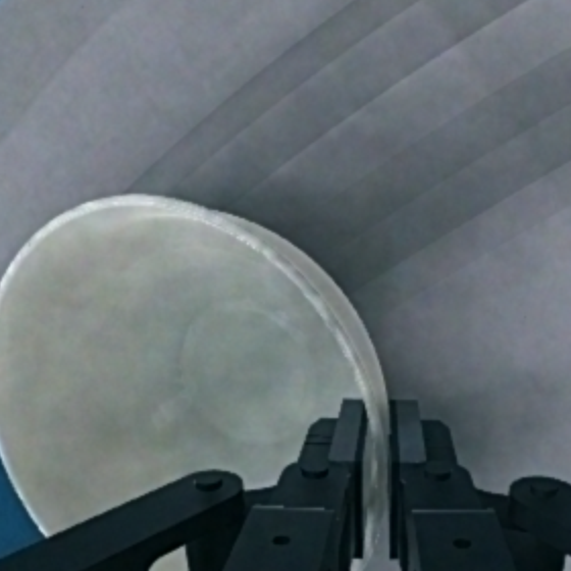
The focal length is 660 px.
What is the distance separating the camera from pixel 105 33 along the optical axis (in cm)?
22.9

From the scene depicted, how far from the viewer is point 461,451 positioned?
0.204 metres

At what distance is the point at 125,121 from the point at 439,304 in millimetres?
128

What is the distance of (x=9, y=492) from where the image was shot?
0.308 m

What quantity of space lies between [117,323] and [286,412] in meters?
0.061

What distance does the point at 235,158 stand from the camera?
20.3 cm

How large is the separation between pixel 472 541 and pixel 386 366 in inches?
5.11

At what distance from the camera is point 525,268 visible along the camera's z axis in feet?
0.607

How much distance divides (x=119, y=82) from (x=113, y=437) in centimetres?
12.4

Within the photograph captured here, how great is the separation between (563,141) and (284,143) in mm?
80

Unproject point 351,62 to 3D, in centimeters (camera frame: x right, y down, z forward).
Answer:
(1.7, -6.4, 18.3)

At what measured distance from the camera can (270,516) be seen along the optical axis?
3.52 inches

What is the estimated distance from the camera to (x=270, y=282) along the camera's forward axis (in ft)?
0.629

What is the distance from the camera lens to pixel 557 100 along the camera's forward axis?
167mm

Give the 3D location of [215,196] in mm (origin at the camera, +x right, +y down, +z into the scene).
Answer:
(-22, -28, 208)

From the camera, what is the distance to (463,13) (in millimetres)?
167

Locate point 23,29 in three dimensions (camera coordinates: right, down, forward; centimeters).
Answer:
(-10.8, -10.5, 24.5)
